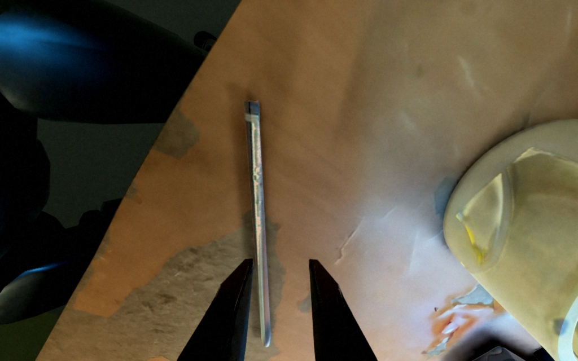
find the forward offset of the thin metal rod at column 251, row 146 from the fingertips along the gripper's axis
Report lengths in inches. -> 1.4 inches
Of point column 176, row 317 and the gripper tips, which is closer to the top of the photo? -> the gripper tips
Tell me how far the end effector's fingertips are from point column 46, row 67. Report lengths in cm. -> 19.4 centimetres
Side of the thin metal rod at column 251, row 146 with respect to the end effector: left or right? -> left
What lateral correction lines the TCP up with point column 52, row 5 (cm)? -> left 14.0 centimetres
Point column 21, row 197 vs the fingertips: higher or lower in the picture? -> higher
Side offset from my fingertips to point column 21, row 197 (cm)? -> left 20.6 centimetres
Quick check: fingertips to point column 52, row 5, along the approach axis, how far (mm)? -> 110 millimetres
